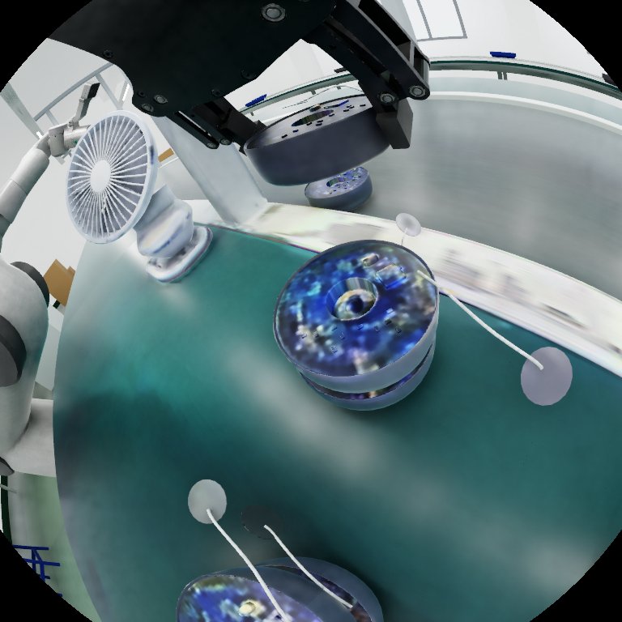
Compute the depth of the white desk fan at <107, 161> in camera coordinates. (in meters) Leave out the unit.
0.194
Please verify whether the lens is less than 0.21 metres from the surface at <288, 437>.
yes
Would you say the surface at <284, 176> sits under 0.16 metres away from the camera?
yes
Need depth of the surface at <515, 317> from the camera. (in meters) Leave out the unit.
0.101
